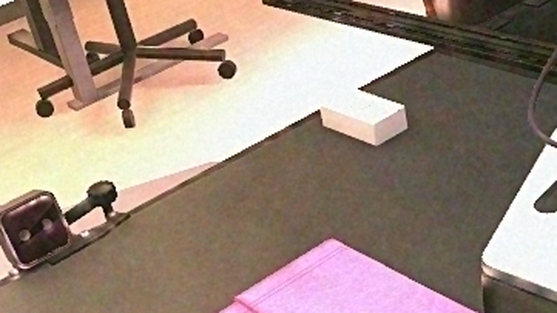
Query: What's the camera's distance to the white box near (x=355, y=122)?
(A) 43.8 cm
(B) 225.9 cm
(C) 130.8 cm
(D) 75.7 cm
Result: (D)
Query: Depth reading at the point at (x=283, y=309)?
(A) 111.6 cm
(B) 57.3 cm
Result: (B)
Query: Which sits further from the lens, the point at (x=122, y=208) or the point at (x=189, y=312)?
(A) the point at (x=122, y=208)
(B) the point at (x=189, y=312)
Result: (A)
